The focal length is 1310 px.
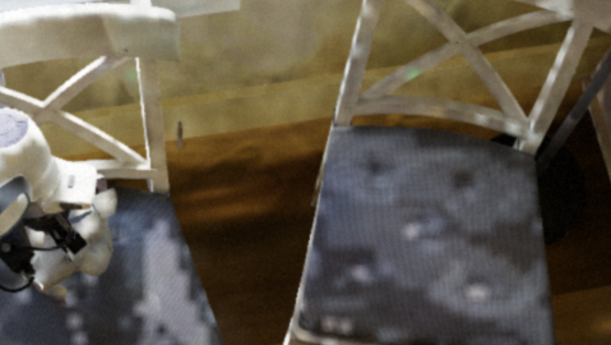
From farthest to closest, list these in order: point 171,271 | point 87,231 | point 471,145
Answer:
point 471,145 → point 171,271 → point 87,231

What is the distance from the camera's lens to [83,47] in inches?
75.72

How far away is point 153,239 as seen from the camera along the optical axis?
7.201 ft

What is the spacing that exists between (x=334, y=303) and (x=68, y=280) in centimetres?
44.2

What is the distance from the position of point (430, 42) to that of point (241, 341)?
0.708m

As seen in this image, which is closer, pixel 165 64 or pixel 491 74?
pixel 491 74

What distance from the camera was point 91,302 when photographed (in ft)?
7.059

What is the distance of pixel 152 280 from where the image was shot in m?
2.171

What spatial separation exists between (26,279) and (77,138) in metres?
0.656

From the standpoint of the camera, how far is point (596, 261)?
276.6cm

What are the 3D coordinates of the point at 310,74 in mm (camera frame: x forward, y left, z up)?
(2658, -10, 197)

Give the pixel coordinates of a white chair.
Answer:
[450,276]

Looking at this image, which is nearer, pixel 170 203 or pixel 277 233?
pixel 170 203

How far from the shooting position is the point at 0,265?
215.3 centimetres

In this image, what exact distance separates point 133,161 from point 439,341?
23.19 inches

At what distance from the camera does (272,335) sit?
264.0cm

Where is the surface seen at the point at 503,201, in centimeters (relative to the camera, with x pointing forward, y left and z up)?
(228.6, -34.5, -5.0)

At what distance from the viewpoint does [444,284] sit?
2214 mm
